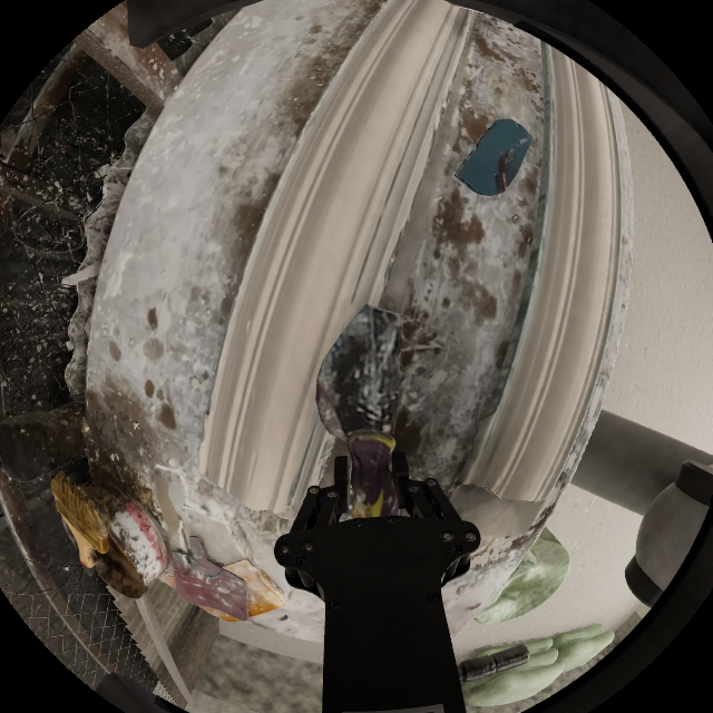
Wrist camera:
* **deeper object, point [504, 267] vs the purple handled scraper at [364, 350]:** Point [504, 267].
* **deeper object, the black grimy bottle at [51, 440] vs the orange scraper at [265, 602]:** The orange scraper.
* **deeper object, the white molding at [553, 319] vs the mauve plastic scraper at [195, 584]:** The mauve plastic scraper.
* **deeper object, point [502, 380] vs point [401, 679]:** Point [502, 380].
* **deeper object, point [537, 94] vs point [428, 32]:** Point [537, 94].
